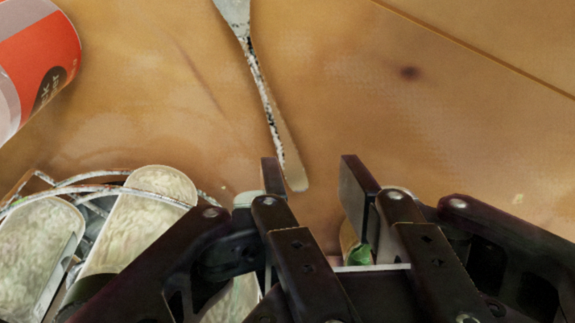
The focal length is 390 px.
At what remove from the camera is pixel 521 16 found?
19.4cm

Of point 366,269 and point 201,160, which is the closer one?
point 366,269

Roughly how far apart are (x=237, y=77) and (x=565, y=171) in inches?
8.28

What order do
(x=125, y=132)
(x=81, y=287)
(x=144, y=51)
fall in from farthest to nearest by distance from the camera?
(x=125, y=132) > (x=144, y=51) > (x=81, y=287)

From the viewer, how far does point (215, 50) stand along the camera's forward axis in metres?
0.20

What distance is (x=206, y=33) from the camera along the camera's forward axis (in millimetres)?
191

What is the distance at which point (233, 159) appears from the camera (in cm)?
23.8

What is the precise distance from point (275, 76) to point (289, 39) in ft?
0.07

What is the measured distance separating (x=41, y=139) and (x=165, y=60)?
9.5cm

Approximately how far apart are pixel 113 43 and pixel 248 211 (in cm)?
12.5

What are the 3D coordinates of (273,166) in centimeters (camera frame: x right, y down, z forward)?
(-0.6, 0.2, 15.7)

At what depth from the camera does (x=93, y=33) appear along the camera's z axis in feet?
0.62

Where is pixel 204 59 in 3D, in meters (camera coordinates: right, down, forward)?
(-0.044, -0.054, 0.199)

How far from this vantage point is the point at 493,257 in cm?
12.6

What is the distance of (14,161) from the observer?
232mm

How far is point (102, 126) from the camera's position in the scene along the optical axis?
22.1 centimetres

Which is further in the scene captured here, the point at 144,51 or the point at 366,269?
the point at 144,51
